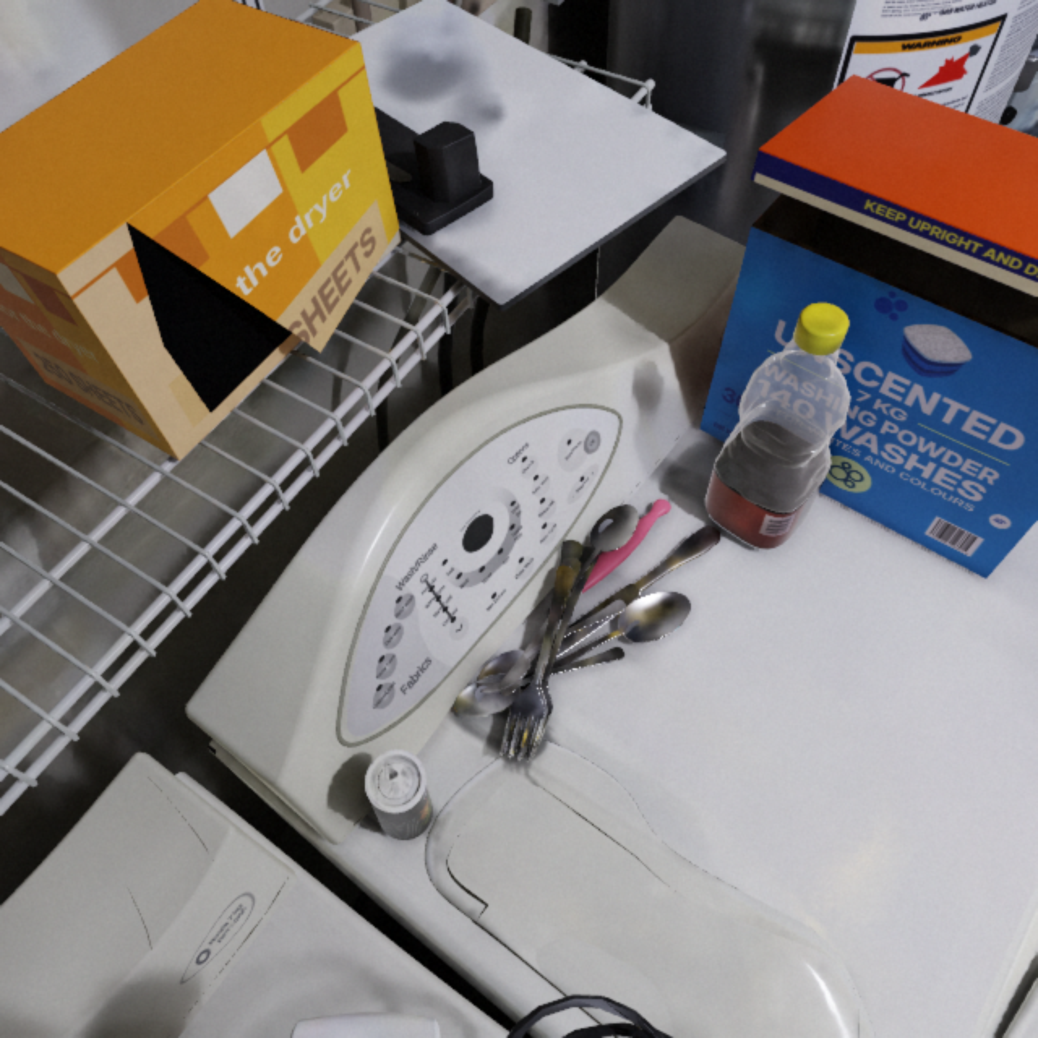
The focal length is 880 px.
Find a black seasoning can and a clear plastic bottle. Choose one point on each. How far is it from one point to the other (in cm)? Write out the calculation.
Black seasoning can: pixel (388, 798), depth ≈ 58.5 cm
Clear plastic bottle: pixel (761, 467), depth ≈ 70.8 cm
Gap across the image ≈ 36.2 cm
Depth gap = 70.8 - 58.5 = 12.3 cm
Total distance = sqrt(gap across the image^2 + depth gap^2) = sqrt(36.2^2 + 12.3^2) = 38.2 cm
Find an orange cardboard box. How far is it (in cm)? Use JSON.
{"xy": [127, 223], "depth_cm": 37.5}
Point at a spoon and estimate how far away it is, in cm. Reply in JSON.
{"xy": [612, 534], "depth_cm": 78.5}
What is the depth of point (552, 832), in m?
0.650
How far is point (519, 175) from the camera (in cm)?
56.8
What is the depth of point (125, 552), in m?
0.872
